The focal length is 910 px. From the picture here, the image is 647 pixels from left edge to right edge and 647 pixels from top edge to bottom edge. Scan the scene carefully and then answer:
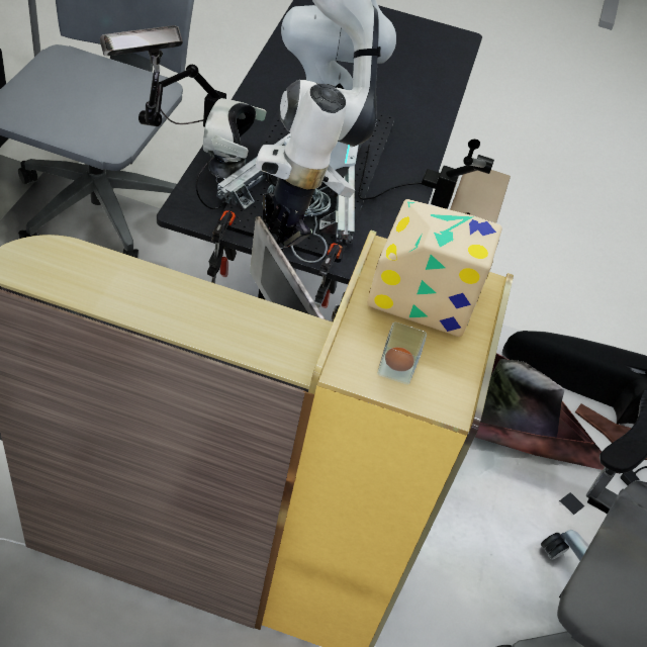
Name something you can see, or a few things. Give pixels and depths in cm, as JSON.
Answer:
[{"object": "chair", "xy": [94, 112], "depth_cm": 268.8}, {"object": "aluminium rail", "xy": [347, 233], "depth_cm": 213.1}, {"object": "clamp", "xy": [220, 261], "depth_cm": 216.3}, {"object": "reddish-brown flat strip", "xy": [611, 433], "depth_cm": 279.9}, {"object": "white vr headset", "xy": [227, 133], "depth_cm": 213.5}]

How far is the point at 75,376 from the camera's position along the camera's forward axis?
5.522ft

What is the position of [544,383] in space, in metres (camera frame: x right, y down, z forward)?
(0.622, 0.169, 2.565)

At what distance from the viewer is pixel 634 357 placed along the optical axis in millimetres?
2825

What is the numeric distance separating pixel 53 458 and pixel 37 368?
308 millimetres

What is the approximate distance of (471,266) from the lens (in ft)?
4.854

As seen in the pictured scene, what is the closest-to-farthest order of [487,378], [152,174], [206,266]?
[487,378] < [206,266] < [152,174]

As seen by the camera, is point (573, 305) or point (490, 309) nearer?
point (490, 309)

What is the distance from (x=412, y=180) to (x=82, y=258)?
40.04 inches

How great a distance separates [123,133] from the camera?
8.685 feet

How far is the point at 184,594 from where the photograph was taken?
222.3 cm

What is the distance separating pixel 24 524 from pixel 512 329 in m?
1.658

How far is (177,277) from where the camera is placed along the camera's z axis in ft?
5.352

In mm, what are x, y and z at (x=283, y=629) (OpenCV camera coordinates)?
(-97, 743, 2212)

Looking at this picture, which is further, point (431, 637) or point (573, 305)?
point (573, 305)

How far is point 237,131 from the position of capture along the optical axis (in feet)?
7.018

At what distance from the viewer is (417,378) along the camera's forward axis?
1531 mm

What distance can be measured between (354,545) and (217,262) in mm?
735
